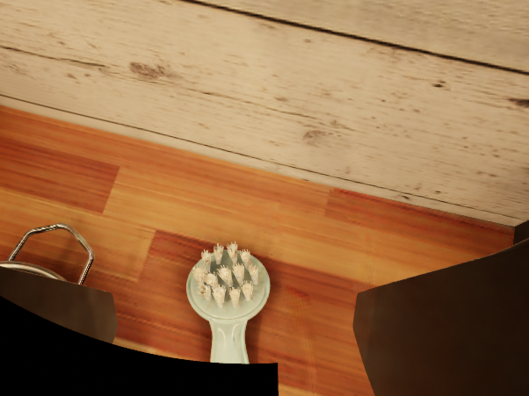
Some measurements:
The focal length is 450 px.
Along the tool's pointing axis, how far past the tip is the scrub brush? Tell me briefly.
0.09 m or so.
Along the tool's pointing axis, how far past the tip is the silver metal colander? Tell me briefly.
0.08 m or so.
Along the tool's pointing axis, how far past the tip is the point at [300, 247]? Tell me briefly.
0.11 m or so.
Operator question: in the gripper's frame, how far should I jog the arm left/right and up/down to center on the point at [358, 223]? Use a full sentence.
The gripper should go 0.06 m to the right and 0.04 m down.
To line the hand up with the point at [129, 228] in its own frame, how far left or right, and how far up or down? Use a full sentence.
The gripper should go 0.06 m to the left and 0.04 m down.
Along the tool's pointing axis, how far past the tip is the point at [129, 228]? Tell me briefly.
0.12 m or so.
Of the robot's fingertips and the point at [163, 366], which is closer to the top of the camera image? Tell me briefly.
The robot's fingertips are nearer the top of the camera image than the point at [163, 366].
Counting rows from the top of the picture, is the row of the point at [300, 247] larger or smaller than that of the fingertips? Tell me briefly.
The row number is smaller for the point at [300, 247].
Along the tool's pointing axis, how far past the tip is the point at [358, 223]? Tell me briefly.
0.12 m or so.
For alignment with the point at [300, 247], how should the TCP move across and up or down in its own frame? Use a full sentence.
Move the gripper 0.03 m to the right and 0.05 m down.
